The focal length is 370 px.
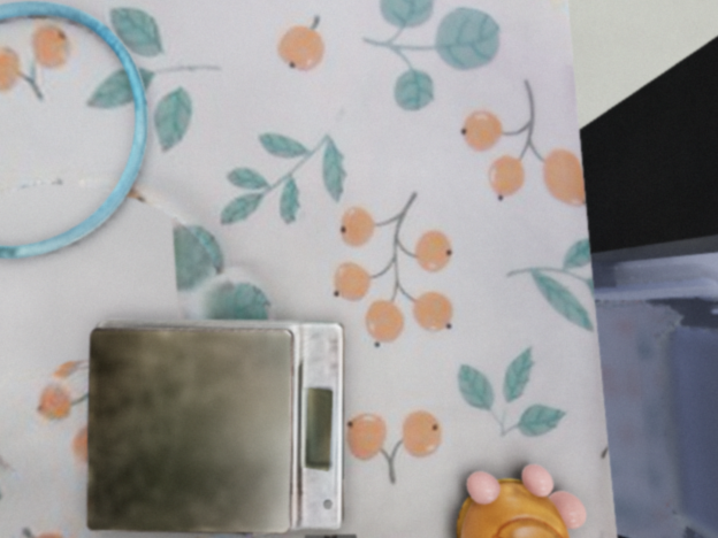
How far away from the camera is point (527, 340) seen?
19.6 cm

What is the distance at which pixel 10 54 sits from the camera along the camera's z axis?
0.192 m

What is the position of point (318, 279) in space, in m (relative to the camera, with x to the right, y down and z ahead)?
(-0.023, 0.007, 0.193)

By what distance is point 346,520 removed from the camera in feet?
0.609

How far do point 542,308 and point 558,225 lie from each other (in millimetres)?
45

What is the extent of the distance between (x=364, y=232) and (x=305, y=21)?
11.8 centimetres

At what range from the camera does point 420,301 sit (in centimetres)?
19.5

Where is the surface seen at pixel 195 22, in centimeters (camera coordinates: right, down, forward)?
(-8.9, -13.2, 19.8)

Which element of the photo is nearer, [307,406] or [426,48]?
[307,406]

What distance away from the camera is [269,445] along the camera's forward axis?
0.170 meters

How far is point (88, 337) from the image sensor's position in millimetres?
185

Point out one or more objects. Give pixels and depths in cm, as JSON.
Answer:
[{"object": "silver scale", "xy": [172, 392], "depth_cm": 16.9}, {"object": "orange turtle toy", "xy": [526, 530], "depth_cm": 16.5}]

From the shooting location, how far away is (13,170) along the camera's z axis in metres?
0.188

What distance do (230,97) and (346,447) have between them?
19.7 centimetres

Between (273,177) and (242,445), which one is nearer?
(242,445)

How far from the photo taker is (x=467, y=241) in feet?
0.649

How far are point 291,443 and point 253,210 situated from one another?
11.9 cm

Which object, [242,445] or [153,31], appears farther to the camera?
[153,31]
